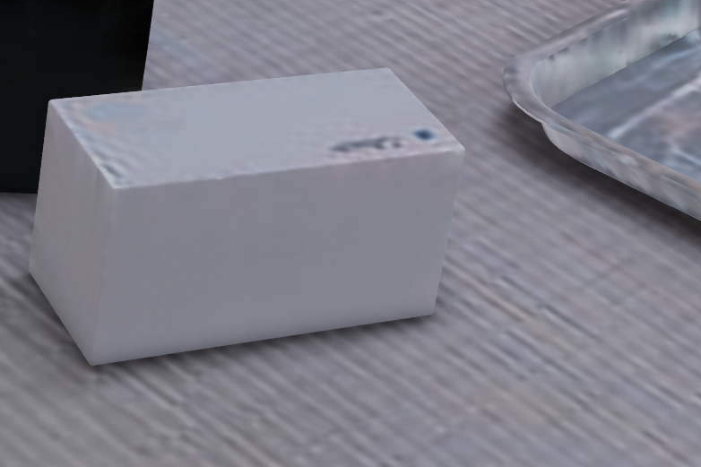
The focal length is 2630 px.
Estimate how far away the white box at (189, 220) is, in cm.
82.7
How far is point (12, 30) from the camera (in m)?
0.854
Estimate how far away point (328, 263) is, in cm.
82.8
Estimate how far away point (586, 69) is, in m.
1.019
